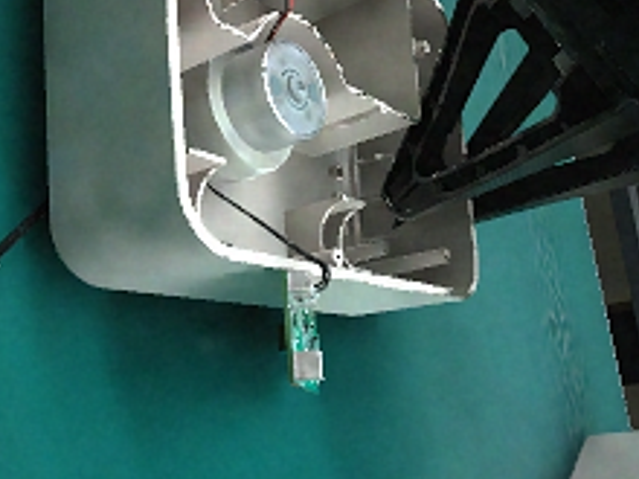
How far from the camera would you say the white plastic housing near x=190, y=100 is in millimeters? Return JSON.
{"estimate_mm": 194}
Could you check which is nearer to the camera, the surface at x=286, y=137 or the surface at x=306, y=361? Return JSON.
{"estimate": "surface at x=306, y=361"}
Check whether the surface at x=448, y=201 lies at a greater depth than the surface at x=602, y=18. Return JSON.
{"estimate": true}
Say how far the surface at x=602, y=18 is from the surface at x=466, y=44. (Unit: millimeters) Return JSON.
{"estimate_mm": 41}
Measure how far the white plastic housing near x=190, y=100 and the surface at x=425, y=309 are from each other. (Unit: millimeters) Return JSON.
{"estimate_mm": 152}
